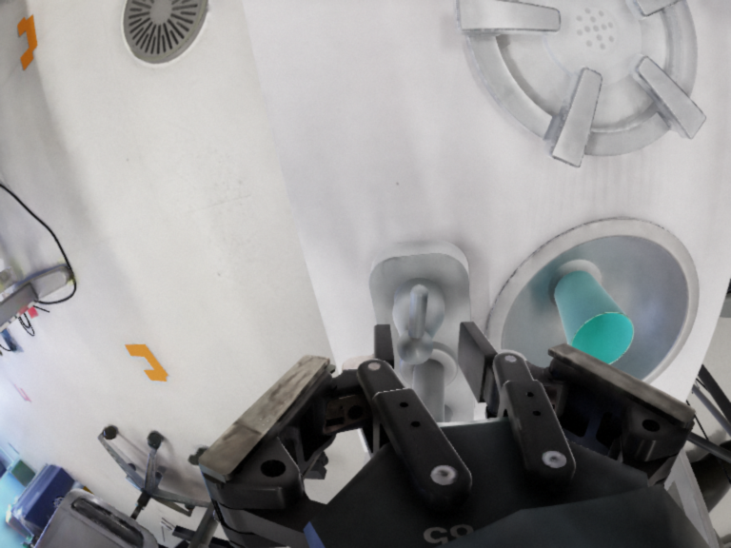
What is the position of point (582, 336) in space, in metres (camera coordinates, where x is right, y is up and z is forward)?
(0.166, -0.048, 0.251)

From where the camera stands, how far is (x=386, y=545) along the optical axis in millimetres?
58

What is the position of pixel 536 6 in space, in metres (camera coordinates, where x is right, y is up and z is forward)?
(0.074, 0.116, 0.121)

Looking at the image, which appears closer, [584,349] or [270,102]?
[270,102]

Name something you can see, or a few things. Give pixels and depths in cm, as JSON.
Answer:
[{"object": "teal cup", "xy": [578, 302], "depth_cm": 23.0}, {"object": "office chair", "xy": [78, 517], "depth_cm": 90.8}, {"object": "faucet handle", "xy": [410, 320], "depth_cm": 16.5}]

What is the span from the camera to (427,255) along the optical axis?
0.649ft

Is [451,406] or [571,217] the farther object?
[451,406]

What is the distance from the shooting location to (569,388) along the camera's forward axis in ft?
0.394

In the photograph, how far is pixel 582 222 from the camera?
0.187 metres

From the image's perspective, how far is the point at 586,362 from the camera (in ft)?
0.358

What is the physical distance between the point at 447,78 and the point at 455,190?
6.0 centimetres

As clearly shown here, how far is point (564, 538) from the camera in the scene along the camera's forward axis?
33mm

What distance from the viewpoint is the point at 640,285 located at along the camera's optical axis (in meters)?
0.239

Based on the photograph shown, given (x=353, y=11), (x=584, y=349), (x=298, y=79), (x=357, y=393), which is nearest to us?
(x=357, y=393)

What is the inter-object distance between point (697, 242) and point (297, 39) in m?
0.270

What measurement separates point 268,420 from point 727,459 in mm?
668

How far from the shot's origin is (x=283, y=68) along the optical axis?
176 mm

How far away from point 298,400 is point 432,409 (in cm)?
11.0
